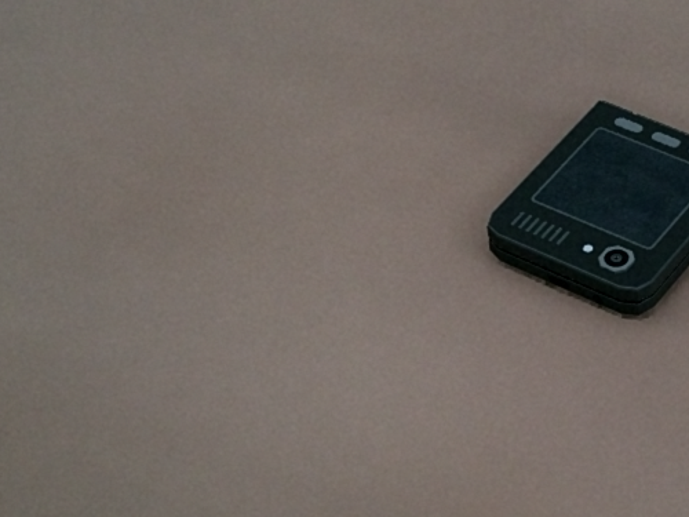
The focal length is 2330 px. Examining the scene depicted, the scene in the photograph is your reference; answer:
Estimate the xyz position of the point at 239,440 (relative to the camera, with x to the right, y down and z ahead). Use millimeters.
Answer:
(-37, 64, 829)

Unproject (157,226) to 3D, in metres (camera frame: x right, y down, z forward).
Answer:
(-0.072, -0.012, 0.913)

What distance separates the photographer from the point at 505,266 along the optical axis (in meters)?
0.872

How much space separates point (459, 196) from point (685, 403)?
0.456 feet

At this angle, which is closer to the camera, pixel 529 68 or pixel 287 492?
pixel 287 492

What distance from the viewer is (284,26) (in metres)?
0.991

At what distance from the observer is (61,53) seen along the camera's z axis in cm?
99.7

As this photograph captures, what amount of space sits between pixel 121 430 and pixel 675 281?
20.8cm

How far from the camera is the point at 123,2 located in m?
1.017

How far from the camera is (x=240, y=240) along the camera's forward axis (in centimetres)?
90.1

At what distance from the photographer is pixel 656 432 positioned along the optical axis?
0.805 metres

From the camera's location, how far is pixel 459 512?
0.792m

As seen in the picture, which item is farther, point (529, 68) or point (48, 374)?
point (529, 68)

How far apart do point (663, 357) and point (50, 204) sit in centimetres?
25.7

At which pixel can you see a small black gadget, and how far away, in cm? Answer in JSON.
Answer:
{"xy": [655, 179], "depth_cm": 87.1}

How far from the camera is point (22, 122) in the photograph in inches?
38.10

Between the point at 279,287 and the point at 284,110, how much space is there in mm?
101
